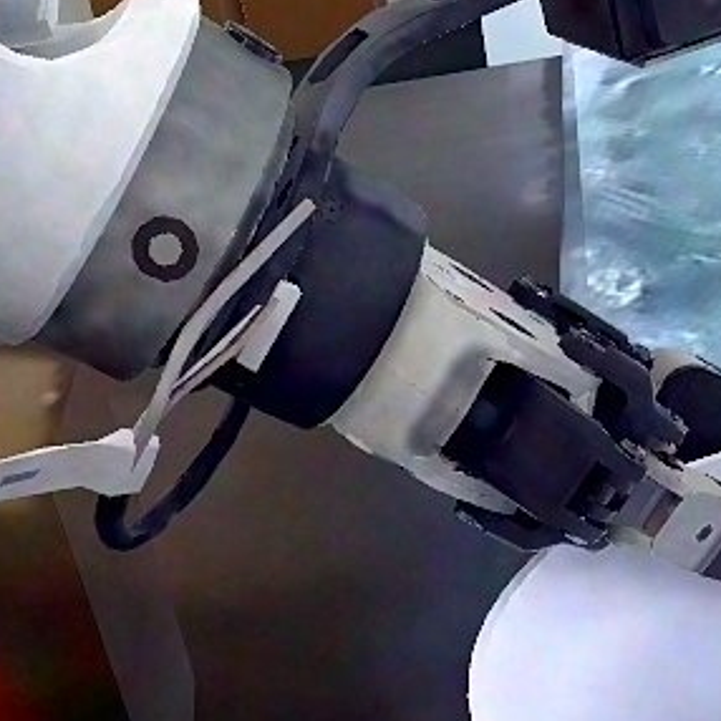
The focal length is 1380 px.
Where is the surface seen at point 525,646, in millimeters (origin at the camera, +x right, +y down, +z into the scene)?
(38, 66, 315)

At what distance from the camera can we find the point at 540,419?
28.9 centimetres

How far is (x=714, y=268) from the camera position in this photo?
0.731 meters

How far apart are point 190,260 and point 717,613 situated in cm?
17.5

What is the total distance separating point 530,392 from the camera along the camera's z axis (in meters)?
0.291

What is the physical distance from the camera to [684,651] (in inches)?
13.88

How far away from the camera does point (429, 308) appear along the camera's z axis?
28.3cm

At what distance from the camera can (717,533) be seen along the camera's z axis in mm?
326

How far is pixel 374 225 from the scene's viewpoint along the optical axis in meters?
0.291

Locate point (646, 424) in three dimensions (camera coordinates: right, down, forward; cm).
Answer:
(6.4, 1.4, 30.8)

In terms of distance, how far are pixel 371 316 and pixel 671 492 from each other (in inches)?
3.32

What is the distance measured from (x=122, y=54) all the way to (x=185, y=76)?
1.4cm

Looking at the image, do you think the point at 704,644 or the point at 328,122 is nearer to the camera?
the point at 328,122

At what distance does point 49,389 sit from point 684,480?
119.8 centimetres

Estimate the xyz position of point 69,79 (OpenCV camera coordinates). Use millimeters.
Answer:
(-51, -49, 254)

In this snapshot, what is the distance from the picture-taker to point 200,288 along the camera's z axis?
0.270 meters

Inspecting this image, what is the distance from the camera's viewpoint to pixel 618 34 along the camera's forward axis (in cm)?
29.0

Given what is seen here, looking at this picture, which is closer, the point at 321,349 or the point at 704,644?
the point at 321,349

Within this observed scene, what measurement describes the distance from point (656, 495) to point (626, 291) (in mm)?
446

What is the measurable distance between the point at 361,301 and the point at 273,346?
0.020m
